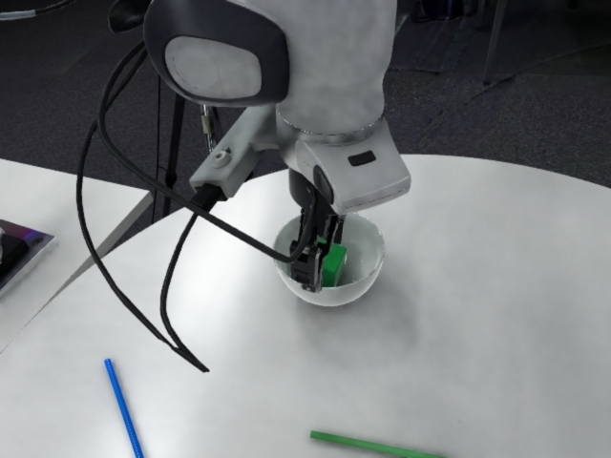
I'd like to know the distance between the green stick seen at [376, 446] and the spot at [162, 332]. Use a full sentence.
=> A straight line from the green stick seen at [376, 446] to the spot at [162, 332] would be 32.6 cm long.
how far is the blue stick seen at [135, 443] from the spot at [423, 259] in real life
Use a full sentence.
=> The distance from the spot at [423, 259] to the blue stick seen at [135, 443] is 46.2 cm.
What distance is the green stick seen at [376, 446] from the camera at? Use a full sentence.
=> Seen from the camera, the green stick seen at [376, 446] lies at a depth of 53.0 cm.
Taking 30 cm as the threshold, is the blue stick seen at [135, 443] beyond it from the camera? Reply YES or NO.
=> YES
In this picture, how far from the camera is the spot at [162, 332]? Use a full sentence.
=> The estimated depth of the spot at [162, 332] from the camera is 67.0 cm.
Please tell me the depth of the spot at [320, 390] as seen from the camera. Use a full sentence.
=> Along the camera's viewing axis, the spot at [320, 390] is 59.0 cm out.
is the spot at [350, 252] nearer to camera compared to the spot at [518, 134]
Reply YES or NO.
=> YES
Which is the far one, the spot at [423, 259] or the spot at [445, 377]? Use a full sentence.
=> Between the spot at [445, 377] and the spot at [423, 259], the one that lies farther from the camera is the spot at [423, 259].
